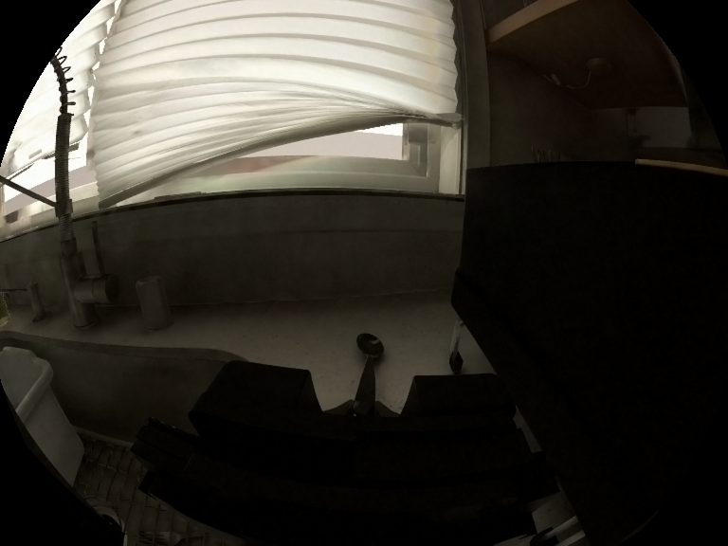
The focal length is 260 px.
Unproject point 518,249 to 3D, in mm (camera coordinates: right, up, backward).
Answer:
(91, 14, -136)

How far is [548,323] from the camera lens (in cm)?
10.6

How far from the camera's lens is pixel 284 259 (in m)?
0.375

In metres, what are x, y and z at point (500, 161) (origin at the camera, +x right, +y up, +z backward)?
(0.267, 0.217, -0.430)

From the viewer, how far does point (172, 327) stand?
28.5 cm

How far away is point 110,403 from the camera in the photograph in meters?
0.238

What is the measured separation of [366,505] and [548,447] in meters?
0.123

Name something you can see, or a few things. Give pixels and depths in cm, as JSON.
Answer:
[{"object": "tap faucet", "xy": [86, 318], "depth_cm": 23.4}, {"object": "tap fixture", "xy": [107, 293], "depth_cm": 24.0}, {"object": "spoon", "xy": [367, 347], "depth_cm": 27.8}]

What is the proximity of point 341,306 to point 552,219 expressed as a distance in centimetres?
31.4

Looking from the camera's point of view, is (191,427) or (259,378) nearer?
(259,378)

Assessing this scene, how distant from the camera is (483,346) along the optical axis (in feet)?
0.566

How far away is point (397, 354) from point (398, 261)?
7.26 inches

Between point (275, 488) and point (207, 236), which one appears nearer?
point (275, 488)

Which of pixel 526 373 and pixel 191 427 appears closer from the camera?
pixel 526 373

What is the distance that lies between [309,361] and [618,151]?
1094 mm

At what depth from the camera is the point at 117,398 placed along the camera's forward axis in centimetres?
24.0

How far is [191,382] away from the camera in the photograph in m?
0.264

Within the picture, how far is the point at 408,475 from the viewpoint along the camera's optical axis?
0.095 feet
